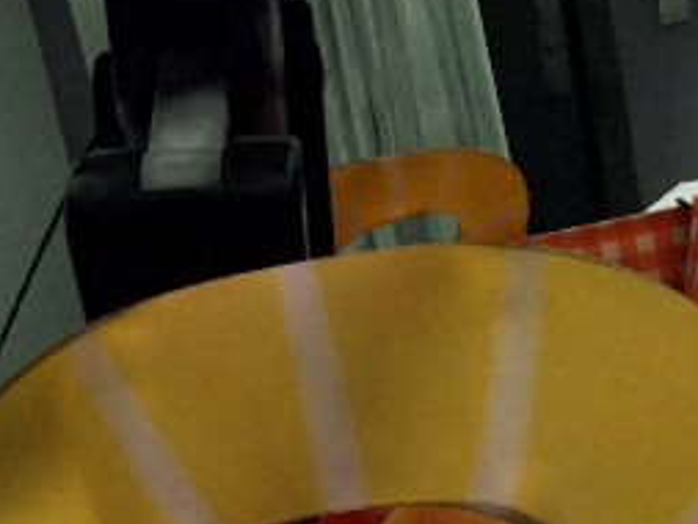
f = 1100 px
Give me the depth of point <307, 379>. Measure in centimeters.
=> 9.7 centimetres
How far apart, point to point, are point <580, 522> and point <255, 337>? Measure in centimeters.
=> 3.2 centimetres
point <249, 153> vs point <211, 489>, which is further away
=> Point <249, 153>
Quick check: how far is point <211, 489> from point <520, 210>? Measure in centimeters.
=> 25.1 centimetres
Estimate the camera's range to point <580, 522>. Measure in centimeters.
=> 9.1 centimetres
